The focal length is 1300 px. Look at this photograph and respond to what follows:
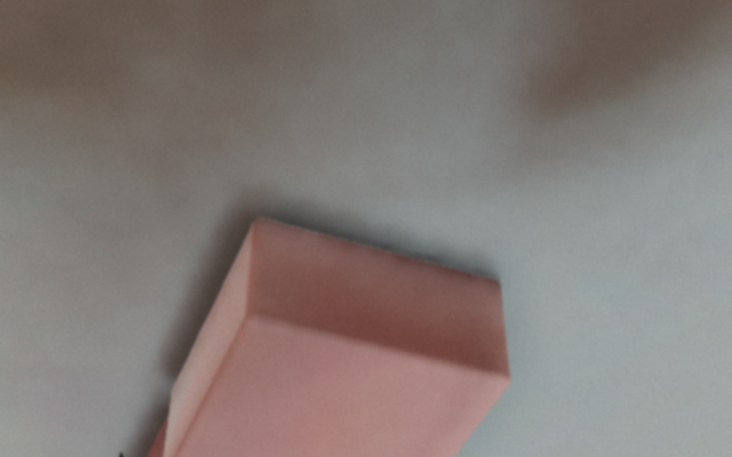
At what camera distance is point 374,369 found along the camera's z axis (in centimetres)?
12.9

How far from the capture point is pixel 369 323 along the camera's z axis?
0.422 feet

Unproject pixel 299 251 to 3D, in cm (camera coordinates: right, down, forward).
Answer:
(-0.7, 0.2, 13.1)

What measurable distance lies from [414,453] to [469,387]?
0.012 meters

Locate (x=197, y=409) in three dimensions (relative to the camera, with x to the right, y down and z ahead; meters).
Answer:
(-0.017, 0.019, 0.132)

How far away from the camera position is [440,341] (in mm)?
131

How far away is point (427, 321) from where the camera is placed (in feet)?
0.434

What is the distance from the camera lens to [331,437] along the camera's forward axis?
13.6cm

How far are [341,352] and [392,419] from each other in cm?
1.2

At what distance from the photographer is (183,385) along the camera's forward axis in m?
0.144

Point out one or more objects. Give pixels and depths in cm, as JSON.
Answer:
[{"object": "small pink block", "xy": [397, 341], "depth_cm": 12.9}]

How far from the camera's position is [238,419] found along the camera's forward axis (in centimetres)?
13.2

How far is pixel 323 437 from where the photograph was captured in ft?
0.444
